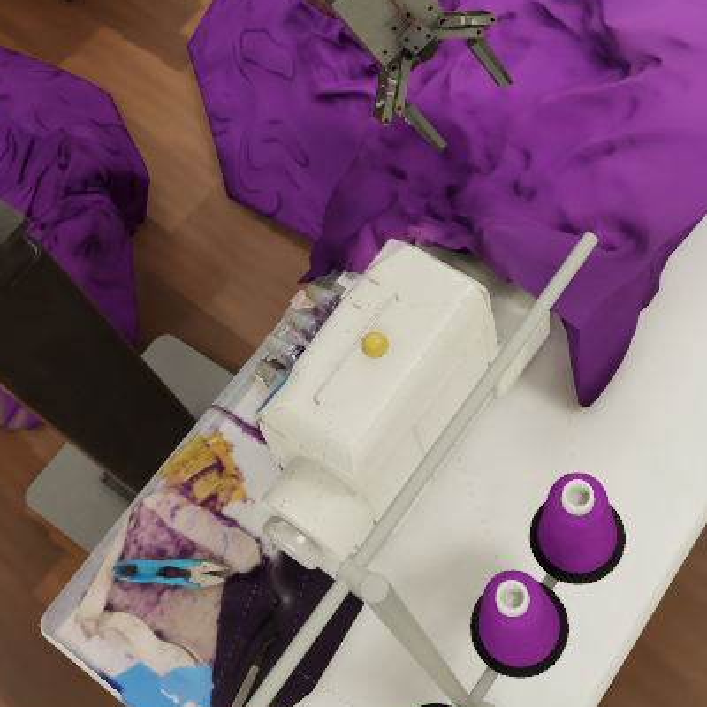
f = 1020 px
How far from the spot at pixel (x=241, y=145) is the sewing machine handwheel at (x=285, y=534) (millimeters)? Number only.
1378
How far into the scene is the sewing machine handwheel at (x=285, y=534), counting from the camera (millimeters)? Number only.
983
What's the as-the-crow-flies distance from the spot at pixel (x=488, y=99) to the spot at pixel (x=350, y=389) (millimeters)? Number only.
471
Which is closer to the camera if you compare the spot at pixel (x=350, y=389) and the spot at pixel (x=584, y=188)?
spot at pixel (x=350, y=389)
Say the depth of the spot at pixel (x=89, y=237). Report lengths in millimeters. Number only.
1990
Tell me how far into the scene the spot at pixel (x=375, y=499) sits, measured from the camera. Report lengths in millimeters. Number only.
991
